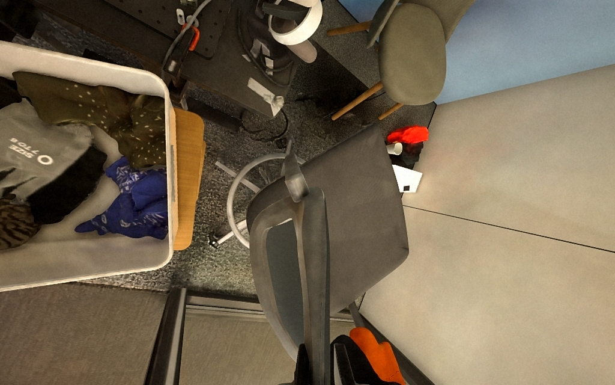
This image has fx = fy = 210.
Question: Report the point-to-point distance between the clamp @ [170, 65] and the grey office chair @ [336, 244]. I need it in inches. Number only.
Answer: 21.3

Question: Looking at this photo, what's the depth of the armchair @ [405, 28]? I need it in inches. Number only.
Answer: 37.3

Question: At what distance from the camera does the olive green cloth @ [142, 122] appear? I need it in inches. Number only.
Answer: 13.6

Question: I'm wondering how far the red-orange cloth @ [411, 132] is from the olive green cloth @ [142, 122]. I need it in inches. Number only.
Answer: 62.4

Question: depth from camera for the clamp @ [170, 65]
I need it in inches. Number only.
Answer: 13.3

